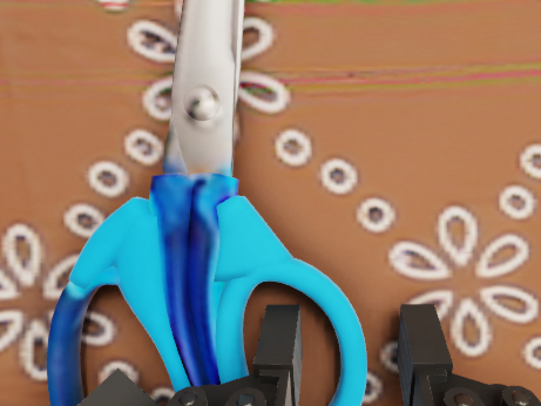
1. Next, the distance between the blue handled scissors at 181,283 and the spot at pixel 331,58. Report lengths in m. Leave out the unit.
0.064
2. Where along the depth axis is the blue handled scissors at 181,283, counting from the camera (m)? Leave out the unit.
0.104
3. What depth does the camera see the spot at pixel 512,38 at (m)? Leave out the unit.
0.105
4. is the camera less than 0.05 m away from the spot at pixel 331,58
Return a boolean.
false
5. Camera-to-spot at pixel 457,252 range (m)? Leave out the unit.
0.107
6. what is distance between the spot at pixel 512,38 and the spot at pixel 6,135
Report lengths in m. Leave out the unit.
0.124
